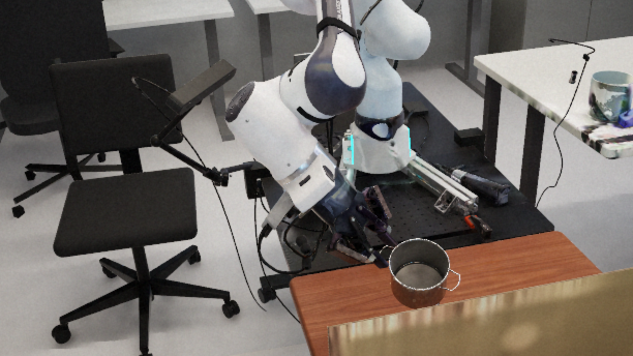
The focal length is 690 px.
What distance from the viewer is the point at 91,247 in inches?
85.45

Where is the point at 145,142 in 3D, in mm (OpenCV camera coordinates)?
(-616, -128, 2488)

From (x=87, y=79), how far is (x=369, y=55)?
46.14 inches

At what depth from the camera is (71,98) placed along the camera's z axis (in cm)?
236.6

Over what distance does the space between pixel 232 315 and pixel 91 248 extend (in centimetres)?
58.1

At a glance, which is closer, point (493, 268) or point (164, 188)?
point (493, 268)

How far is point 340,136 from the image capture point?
201.1 centimetres

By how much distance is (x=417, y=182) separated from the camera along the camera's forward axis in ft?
5.663

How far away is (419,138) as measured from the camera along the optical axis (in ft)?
6.510

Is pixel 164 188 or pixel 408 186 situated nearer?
pixel 408 186

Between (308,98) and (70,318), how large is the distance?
5.766ft

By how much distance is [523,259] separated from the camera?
4.612ft

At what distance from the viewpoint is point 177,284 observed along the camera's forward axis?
8.239 feet

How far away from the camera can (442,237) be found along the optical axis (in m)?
1.519

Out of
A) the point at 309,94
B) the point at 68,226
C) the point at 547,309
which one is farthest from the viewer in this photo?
the point at 68,226

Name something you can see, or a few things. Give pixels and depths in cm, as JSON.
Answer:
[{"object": "chair", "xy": [95, 126], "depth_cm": 242.7}, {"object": "silver metal pot", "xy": [417, 282], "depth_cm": 114.6}]

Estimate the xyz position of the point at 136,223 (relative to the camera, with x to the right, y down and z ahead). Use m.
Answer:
(-0.581, 0.145, 2.228)

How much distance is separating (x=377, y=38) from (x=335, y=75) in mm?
569
